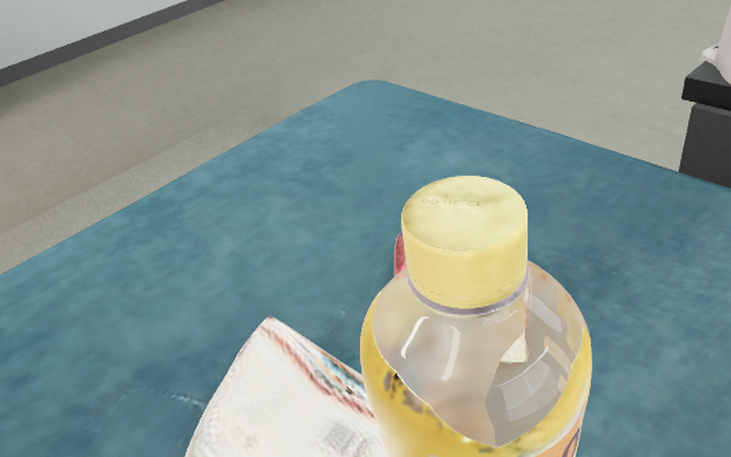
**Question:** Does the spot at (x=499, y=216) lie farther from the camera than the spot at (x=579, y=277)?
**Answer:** No

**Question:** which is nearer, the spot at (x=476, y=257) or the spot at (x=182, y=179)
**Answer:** Going with the spot at (x=476, y=257).

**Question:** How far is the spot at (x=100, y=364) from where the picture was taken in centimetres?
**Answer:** About 41.4 centimetres from the camera.

